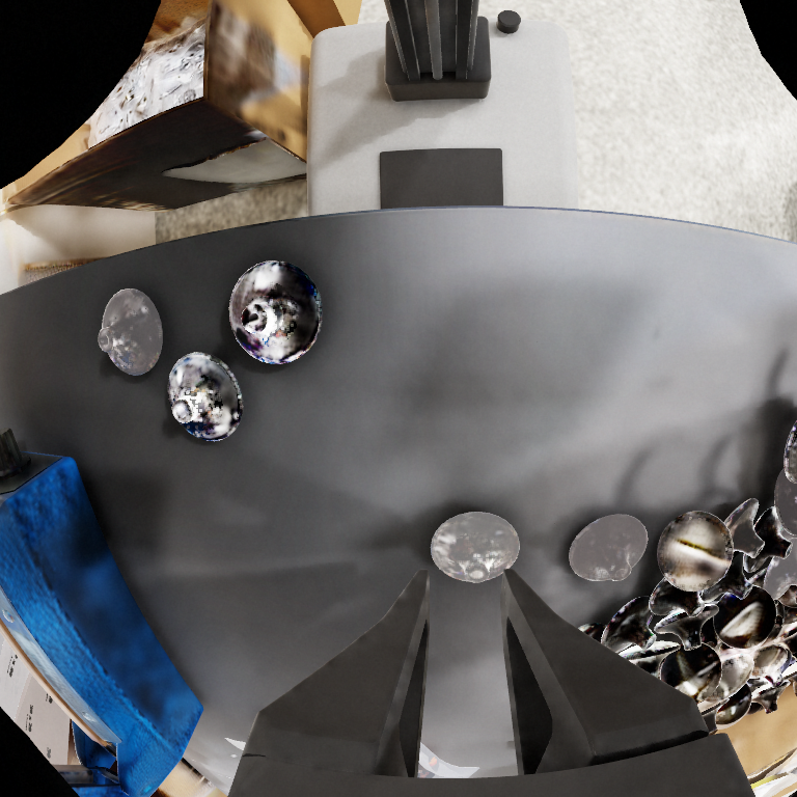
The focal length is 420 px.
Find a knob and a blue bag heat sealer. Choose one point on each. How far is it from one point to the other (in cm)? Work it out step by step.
Knob: pixel (463, 536), depth ≈ 13.1 cm
Blue bag heat sealer: pixel (135, 687), depth ≈ 13.6 cm
Gap across the image ≈ 19.9 cm
Depth gap = 13.6 − 13.1 = 0.5 cm
Total distance = √(gap across the image² + depth gap²) = √(19.9² + 0.5²) = 19.9 cm
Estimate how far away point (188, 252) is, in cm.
11.1
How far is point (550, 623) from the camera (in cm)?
7.8
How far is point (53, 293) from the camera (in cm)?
11.3
